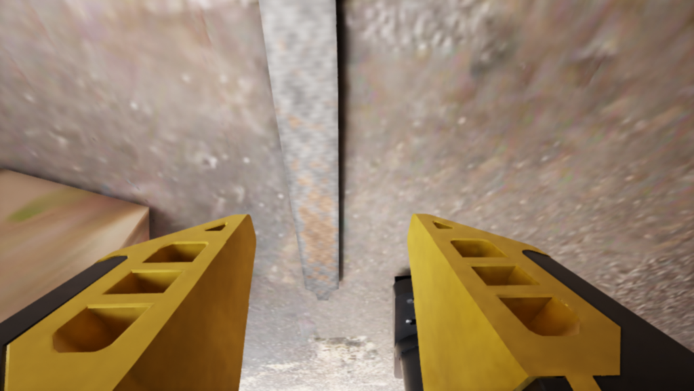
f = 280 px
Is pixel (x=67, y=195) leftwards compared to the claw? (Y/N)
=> Y
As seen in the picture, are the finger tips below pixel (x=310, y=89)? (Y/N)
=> Y
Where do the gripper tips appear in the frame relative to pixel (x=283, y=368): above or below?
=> above
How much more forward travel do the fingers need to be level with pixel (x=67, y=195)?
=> roughly 1.7 inches
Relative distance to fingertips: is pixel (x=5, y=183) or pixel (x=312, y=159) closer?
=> pixel (x=312, y=159)
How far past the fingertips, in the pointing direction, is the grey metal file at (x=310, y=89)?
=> roughly 1.5 inches
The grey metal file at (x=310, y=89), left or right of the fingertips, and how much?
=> 0.3 inches to the left
